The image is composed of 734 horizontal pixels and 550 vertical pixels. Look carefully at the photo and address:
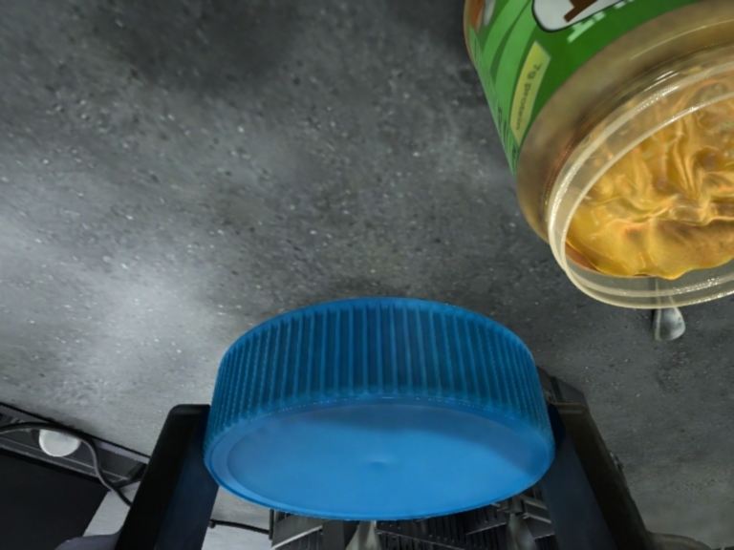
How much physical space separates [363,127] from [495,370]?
16.7cm

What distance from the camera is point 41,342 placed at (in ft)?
1.161

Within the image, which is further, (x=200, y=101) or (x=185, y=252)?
(x=185, y=252)

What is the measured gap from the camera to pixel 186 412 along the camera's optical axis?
0.325ft

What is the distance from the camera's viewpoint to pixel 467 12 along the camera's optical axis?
182 mm

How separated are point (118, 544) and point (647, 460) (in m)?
0.607

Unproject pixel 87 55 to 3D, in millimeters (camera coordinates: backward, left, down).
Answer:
(-203, 112, -88)

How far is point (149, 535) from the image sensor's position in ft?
0.256

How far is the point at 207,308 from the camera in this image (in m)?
0.330

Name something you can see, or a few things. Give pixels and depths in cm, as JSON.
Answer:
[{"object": "blue jar lid", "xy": [455, 388], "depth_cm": 8.1}, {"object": "black power cable", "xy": [77, 433], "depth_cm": 44.8}]

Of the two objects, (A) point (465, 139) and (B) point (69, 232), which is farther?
(B) point (69, 232)

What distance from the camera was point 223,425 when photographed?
0.089 meters

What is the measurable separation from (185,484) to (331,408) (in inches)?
1.23

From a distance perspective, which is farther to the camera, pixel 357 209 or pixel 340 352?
pixel 357 209

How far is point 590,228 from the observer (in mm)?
131

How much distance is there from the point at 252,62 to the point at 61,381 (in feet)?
1.042

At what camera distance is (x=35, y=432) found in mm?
492

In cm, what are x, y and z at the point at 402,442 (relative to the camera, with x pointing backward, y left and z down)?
(-9.8, -0.7, 3.2)
